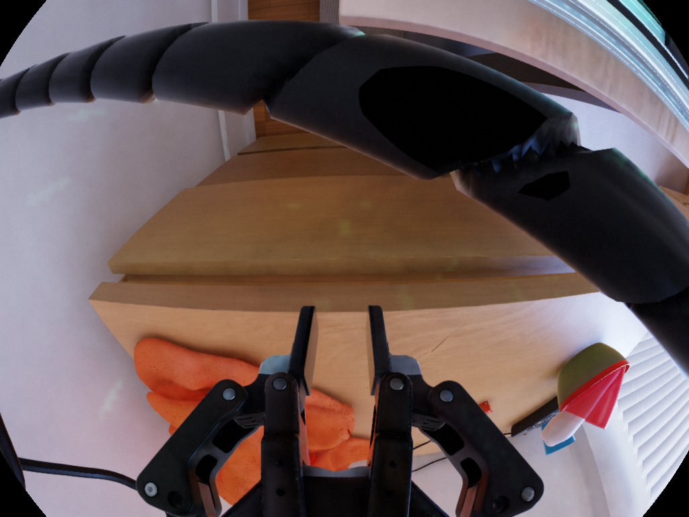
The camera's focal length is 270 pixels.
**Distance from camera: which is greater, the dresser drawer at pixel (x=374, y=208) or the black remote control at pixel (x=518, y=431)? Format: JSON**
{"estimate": "black remote control"}

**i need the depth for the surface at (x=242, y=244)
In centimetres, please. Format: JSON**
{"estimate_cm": 24}

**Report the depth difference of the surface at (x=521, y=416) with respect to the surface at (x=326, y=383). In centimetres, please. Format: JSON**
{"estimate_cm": 13}

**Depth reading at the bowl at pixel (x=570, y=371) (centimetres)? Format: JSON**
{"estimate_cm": 24}

